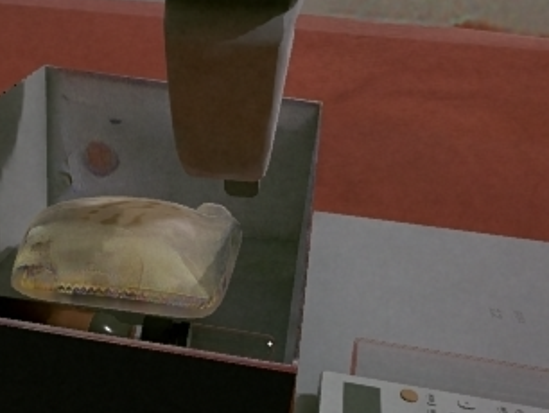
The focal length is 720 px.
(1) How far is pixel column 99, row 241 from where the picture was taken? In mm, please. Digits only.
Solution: 482
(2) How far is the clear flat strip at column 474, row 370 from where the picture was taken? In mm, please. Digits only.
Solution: 397
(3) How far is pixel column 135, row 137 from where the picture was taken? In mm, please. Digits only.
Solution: 595
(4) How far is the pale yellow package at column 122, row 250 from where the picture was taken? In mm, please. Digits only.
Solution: 479
